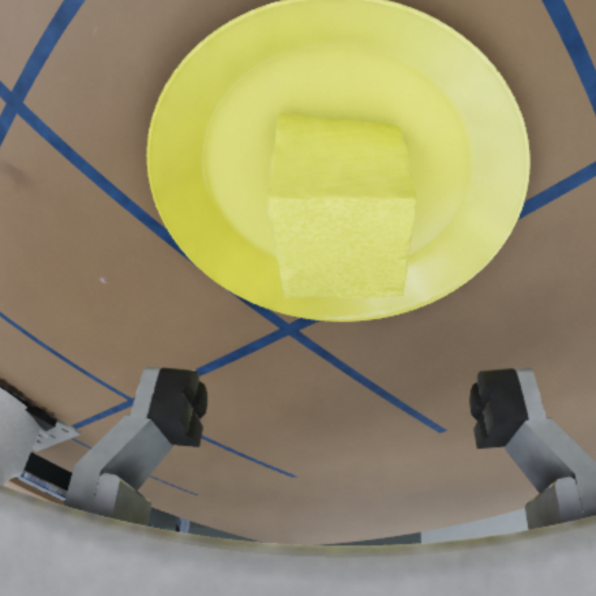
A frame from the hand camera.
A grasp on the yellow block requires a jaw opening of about 5.4 centimetres.
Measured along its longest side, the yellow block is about 7.9 centimetres.
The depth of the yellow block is 15.8 centimetres.
